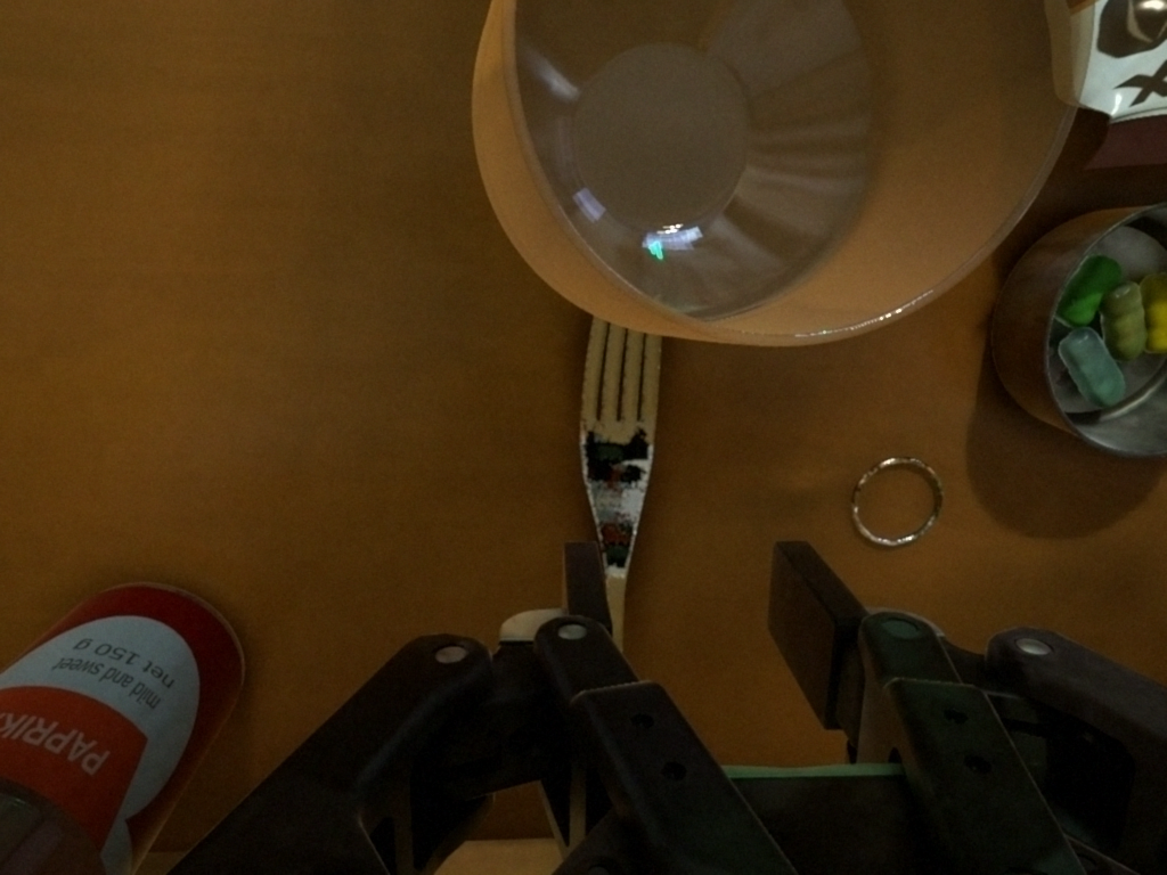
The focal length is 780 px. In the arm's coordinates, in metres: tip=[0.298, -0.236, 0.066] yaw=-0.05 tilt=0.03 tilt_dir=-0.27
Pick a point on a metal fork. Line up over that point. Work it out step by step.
Metal fork: at (613, 442)
Going straight down, the gripper lands at: (643, 493)
Offset right in the image ≈ -0.009 m
Offset up in the image ≈ 0.015 m
Image right, in the arm's axes = (cos(yaw), sin(yaw)) = (cos(-0.05), sin(-0.05)) = (0.999, -0.050)
Image up, in the arm's axes = (-sin(yaw), cos(yaw)) = (0.050, 0.999)
Move = offset right × image right + offset up × image up = -0.009 × (0.999, -0.050) + 0.015 × (0.050, 0.999) = (-0.008, 0.015) m
Goal = tip + move = (0.298, -0.236) + (-0.008, 0.015) = (0.290, -0.221) m
Length of the move = √((-0.008)² + 0.015²) = 0.017 m
Lined up before moving (within 0.02 m)? 0.017 < 0.02, so yes
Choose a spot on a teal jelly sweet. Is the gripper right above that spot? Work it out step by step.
Teal jelly sweet: at (1101, 384)
Going straight down, the gripper lands at: (643, 493)
Offset right in the image ≈ 0.127 m
Offset up in the image ≈ 0.034 m
Image right, in the arm's axes = (cos(yaw), sin(yaw)) = (cos(-0.05), sin(-0.05)) = (0.999, -0.050)
Image up, in the arm's axes = (-sin(yaw), cos(yaw)) = (0.050, 0.999)
Move = offset right × image right + offset up × image up = 0.127 × (0.999, -0.050) + 0.034 × (0.050, 0.999) = (0.129, 0.028) m
Goal = tip + move = (0.298, -0.236) + (0.129, 0.028) = (0.427, -0.208) m
Length of the move = √(0.129² + 0.028²) = 0.132 m
Lined up (within 0.02 m)? 0.132 ≥ 0.02, so no
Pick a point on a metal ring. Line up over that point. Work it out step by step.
Metal ring: at (912, 460)
Going straight down, the gripper lands at: (643, 493)
Offset right in the image ≈ 0.081 m
Offset up in the image ≈ 0.009 m
Image right, in the arm's axes = (cos(yaw), sin(yaw)) = (cos(-0.05), sin(-0.05)) = (0.999, -0.050)
Image up, in the arm's axes = (-sin(yaw), cos(yaw)) = (0.050, 0.999)
Move = offset right × image right + offset up × image up = 0.081 × (0.999, -0.050) + 0.009 × (0.050, 0.999) = (0.081, 0.005) m
Goal = tip + move = (0.298, -0.236) + (0.081, 0.005) = (0.379, -0.231) m
Length of the move = √(0.081² + 0.005²) = 0.081 m
Lined up before moving (within 0.02 m)? 0.081 ≥ 0.02, so no
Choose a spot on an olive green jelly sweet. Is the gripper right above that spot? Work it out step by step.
Olive green jelly sweet: at (1119, 301)
Going straight down, the gripper lands at: (643, 493)
Offset right in the image ≈ 0.127 m
Offset up in the image ≈ 0.057 m
Image right, in the arm's axes = (cos(yaw), sin(yaw)) = (cos(-0.05), sin(-0.05)) = (0.999, -0.050)
Image up, in the arm's axes = (-sin(yaw), cos(yaw)) = (0.050, 0.999)
Move = offset right × image right + offset up × image up = 0.127 × (0.999, -0.050) + 0.057 × (0.050, 0.999) = (0.130, 0.051) m
Goal = tip + move = (0.298, -0.236) + (0.130, 0.051) = (0.428, -0.185) m
Length of the move = √(0.130² + 0.051²) = 0.140 m
Lined up (within 0.02 m)? 0.140 ≥ 0.02, so no
